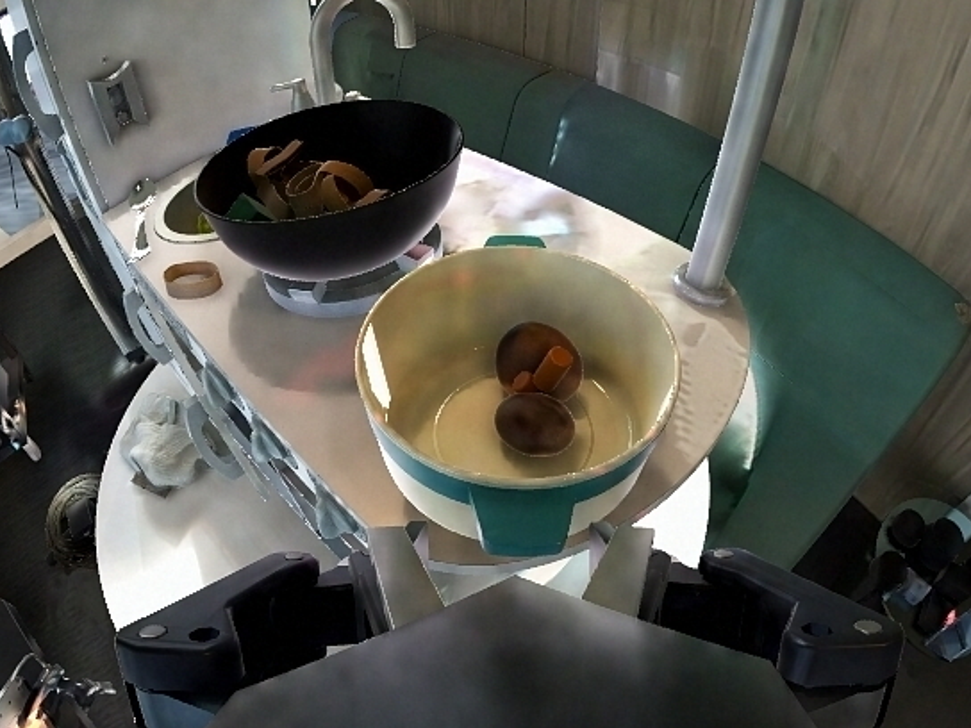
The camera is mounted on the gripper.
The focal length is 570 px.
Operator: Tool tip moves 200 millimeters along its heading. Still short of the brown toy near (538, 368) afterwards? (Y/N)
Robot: N.
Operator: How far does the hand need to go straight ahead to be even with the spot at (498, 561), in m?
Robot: 0.067 meters in the pointing direction.
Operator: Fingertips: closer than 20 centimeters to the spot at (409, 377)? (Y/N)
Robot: Y.
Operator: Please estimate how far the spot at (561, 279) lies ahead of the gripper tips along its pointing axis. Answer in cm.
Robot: 8.5 centimeters.
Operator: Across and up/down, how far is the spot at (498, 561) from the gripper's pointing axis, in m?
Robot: The in-plane displacement from the gripper axis to the spot at (498, 561) amounts to 0.004 meters left and 0.027 meters down.
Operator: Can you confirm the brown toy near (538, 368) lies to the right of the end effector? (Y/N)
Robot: Y.
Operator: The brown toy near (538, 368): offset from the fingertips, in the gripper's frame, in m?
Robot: The gripper should go 0.013 meters right, 0.059 meters up and 0.074 meters forward.
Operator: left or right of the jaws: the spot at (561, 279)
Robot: Right for the spot at (561, 279).
